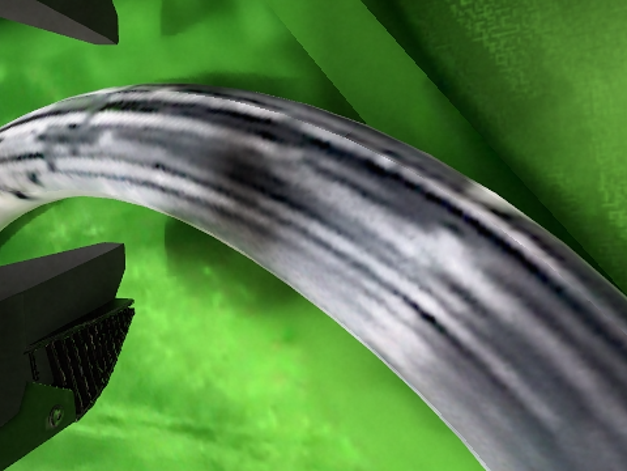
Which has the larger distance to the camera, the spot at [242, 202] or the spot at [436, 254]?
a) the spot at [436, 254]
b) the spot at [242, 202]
b) the spot at [242, 202]

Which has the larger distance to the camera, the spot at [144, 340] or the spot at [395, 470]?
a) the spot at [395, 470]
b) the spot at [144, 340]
b) the spot at [144, 340]

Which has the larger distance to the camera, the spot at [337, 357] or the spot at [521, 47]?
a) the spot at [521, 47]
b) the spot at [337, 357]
b) the spot at [337, 357]

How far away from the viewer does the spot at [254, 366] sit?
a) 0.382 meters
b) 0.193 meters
b) 0.193 meters

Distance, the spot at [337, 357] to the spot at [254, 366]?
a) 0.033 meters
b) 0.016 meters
a) 0.033 meters

